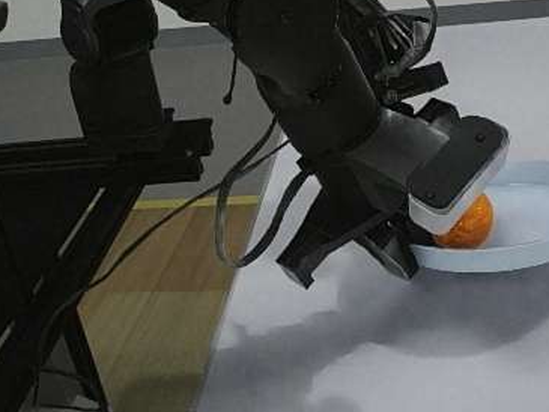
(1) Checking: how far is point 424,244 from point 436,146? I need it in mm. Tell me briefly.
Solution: About 125 mm apart.
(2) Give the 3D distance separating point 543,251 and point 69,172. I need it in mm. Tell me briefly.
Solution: About 638 mm apart.
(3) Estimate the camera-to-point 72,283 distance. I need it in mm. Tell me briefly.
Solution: Looks like 768 mm.
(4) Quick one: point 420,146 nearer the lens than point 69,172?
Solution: yep
